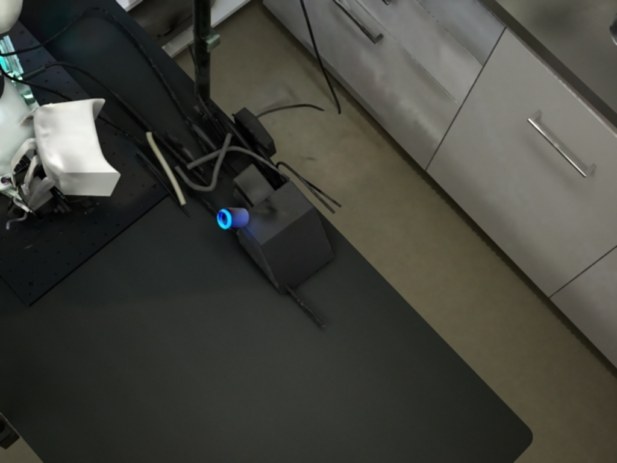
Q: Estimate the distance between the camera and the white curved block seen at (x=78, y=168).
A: approx. 147 cm
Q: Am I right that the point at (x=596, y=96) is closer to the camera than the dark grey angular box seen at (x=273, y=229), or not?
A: no
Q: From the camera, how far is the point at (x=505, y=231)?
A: approx. 254 cm
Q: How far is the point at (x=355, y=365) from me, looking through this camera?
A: approx. 161 cm
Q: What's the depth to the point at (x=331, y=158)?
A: approx. 276 cm
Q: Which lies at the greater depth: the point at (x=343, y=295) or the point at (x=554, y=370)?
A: the point at (x=554, y=370)
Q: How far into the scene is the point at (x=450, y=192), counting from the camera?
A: approx. 264 cm
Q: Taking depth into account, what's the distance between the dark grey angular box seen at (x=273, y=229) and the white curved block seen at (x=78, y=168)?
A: approx. 31 cm
